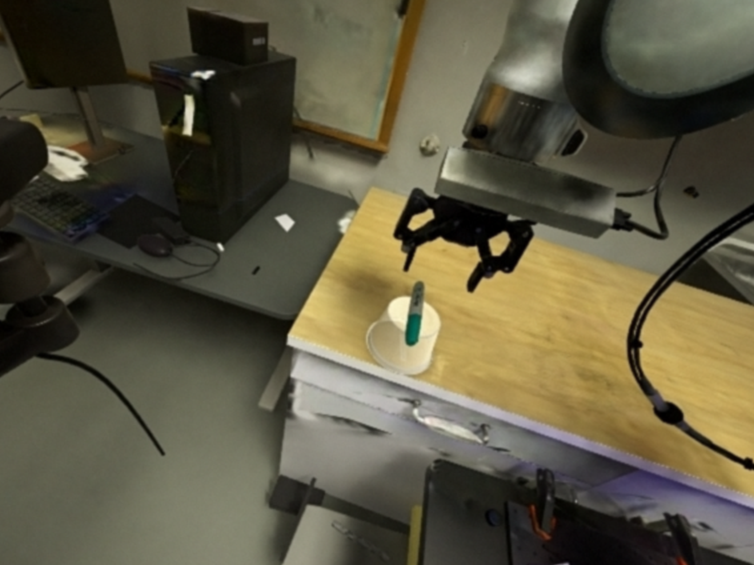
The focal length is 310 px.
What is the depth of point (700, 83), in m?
0.13
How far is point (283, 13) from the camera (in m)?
1.00
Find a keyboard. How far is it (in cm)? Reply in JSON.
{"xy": [63, 224], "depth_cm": 81.1}
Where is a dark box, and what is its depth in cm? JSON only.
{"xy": [232, 39], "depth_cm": 72.8}
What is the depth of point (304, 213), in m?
1.13
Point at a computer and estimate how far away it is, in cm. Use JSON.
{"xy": [240, 111], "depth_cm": 74.7}
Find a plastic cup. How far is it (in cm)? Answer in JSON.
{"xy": [396, 348], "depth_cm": 46.4}
